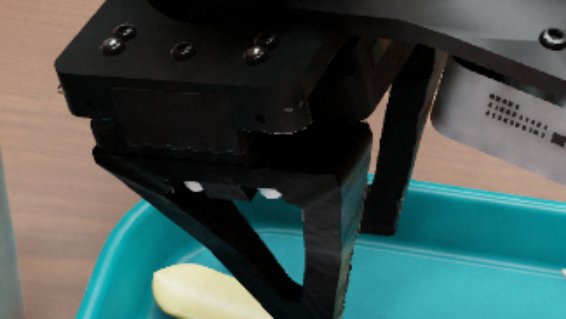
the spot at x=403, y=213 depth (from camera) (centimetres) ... 66.3
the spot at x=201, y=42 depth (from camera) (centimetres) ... 52.3
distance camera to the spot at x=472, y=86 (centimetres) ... 50.4
